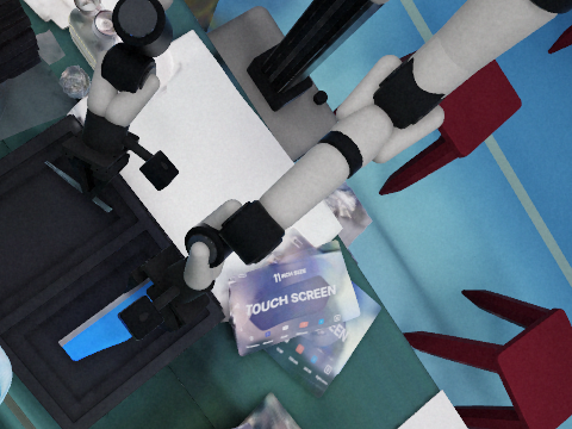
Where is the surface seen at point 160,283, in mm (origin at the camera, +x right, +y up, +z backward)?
(-171, -93, -666)

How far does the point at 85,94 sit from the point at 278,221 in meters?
0.45

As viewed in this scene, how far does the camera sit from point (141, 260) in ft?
2.60

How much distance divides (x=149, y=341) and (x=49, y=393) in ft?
0.54

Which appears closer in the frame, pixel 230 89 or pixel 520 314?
pixel 230 89

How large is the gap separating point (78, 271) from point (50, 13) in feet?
1.45

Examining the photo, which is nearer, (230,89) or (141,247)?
(141,247)

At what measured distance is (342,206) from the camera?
1.18 m

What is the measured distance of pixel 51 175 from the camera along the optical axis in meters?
0.76

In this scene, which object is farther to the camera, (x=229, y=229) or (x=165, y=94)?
(x=165, y=94)

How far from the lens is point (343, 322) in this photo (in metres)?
0.97

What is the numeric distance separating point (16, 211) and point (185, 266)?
30.0cm

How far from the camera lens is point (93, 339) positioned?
721mm

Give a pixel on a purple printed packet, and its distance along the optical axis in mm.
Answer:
(303, 284), 938 mm

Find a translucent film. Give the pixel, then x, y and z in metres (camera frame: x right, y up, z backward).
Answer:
(13, 100), at (-0.443, 0.185, -0.798)

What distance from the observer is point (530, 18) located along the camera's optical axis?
530 mm

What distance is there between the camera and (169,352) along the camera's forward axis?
30.63 inches

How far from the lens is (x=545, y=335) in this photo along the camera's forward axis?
4.994 ft

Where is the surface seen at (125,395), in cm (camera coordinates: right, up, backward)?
(-25.0, -28.1, -75.3)
